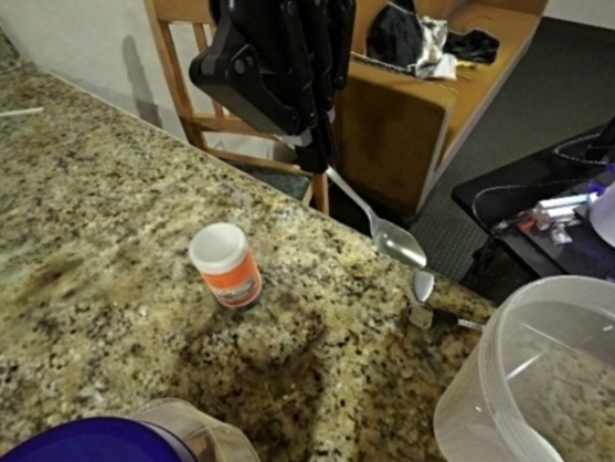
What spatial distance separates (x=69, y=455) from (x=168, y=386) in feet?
0.628

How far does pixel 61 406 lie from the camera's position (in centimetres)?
32.4

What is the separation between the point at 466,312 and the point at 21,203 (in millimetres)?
618

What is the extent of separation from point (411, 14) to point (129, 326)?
1826mm

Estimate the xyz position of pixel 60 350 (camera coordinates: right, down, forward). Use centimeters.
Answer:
(-25.4, 12.5, 35.7)

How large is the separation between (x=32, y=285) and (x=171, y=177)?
21.5cm

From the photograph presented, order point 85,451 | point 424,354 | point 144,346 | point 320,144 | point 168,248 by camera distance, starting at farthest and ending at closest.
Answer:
1. point 168,248
2. point 144,346
3. point 424,354
4. point 320,144
5. point 85,451

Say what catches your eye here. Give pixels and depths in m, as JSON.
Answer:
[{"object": "keys", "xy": [421, 287], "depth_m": 0.360}, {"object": "metal spoon", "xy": [399, 248], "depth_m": 0.261}]

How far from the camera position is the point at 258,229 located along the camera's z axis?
43.6 centimetres

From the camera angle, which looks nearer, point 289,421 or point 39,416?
point 289,421

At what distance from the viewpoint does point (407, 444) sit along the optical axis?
275mm

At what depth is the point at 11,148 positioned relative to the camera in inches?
23.01

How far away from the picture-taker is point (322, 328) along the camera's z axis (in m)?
0.345

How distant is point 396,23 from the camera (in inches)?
58.95

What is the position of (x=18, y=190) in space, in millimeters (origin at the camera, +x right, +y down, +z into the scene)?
(-427, -60, 518)

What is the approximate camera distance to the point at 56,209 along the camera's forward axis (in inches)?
19.17

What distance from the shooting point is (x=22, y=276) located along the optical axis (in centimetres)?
42.0

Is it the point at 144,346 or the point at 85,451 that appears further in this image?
the point at 144,346
